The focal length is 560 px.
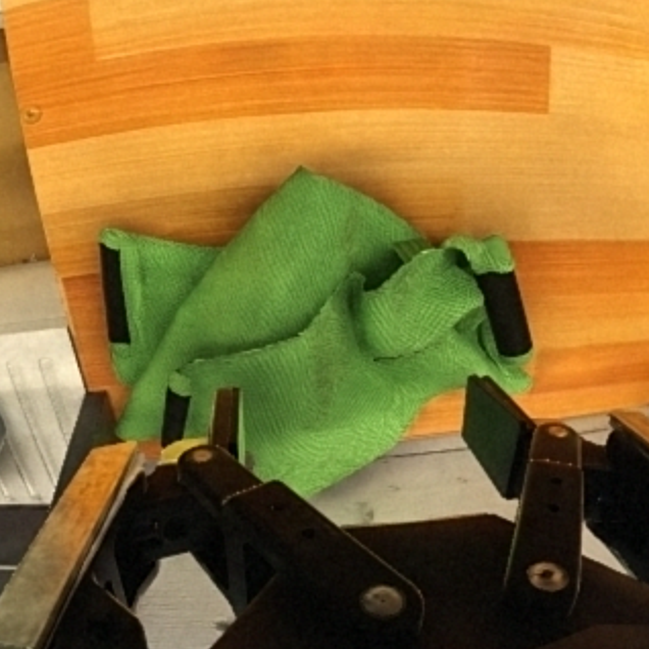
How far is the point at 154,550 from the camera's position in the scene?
0.108m

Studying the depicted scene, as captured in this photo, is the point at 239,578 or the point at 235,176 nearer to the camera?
the point at 239,578

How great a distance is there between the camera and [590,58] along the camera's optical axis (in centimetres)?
21.2

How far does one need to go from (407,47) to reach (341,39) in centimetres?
2.6

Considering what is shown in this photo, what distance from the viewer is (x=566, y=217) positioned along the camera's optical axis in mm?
247

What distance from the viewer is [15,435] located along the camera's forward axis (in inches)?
10.47

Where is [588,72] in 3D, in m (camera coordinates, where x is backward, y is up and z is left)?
(-0.215, 0.113, -0.119)

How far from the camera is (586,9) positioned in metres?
0.201

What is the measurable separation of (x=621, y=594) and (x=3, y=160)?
0.343 metres

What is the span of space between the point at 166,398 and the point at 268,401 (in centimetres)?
4.9

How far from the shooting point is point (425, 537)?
0.303 feet

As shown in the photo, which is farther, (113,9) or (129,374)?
(129,374)

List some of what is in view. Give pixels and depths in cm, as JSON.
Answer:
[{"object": "green towel", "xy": [354, 301], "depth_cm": 23.0}]

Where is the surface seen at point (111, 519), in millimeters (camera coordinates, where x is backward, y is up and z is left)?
(-91, -35, 38)

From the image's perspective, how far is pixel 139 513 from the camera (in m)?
0.104

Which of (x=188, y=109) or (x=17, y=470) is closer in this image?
(x=188, y=109)

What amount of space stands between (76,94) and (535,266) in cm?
21.7

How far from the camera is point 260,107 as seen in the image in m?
0.208
